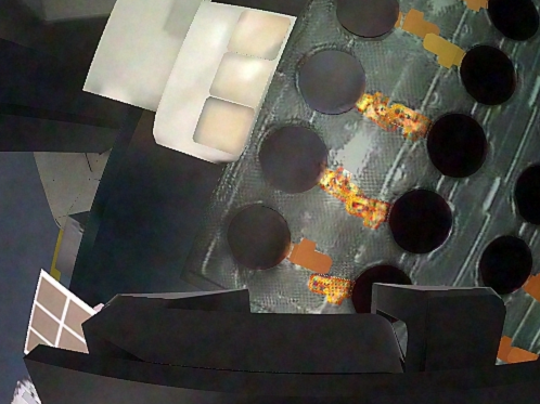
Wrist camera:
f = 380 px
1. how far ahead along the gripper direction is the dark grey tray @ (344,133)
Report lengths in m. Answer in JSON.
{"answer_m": 0.087}
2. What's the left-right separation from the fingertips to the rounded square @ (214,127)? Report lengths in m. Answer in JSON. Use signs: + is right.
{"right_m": -0.055}
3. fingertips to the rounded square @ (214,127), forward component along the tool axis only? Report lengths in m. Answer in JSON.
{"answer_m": 0.059}
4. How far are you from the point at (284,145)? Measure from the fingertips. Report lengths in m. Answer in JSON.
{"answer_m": 0.109}
